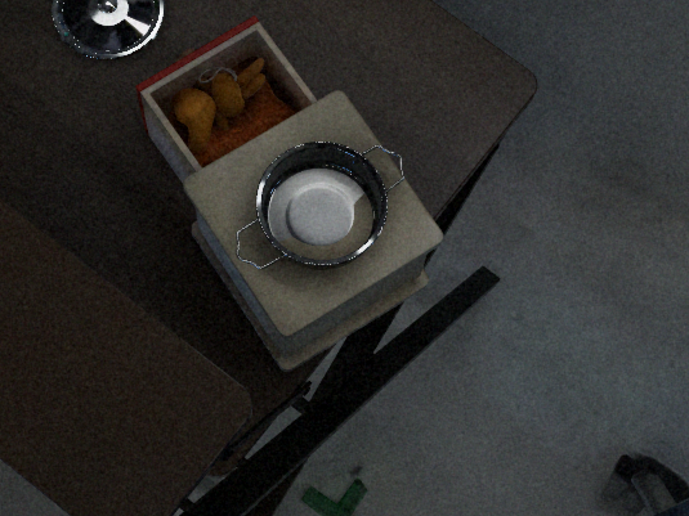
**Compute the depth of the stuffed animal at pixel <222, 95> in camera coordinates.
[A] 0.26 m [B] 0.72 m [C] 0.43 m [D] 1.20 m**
D

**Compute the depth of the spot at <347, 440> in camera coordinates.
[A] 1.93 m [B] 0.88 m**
A

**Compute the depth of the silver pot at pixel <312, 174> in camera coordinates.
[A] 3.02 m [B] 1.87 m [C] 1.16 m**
C

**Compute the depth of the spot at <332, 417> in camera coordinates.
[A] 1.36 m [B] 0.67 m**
A

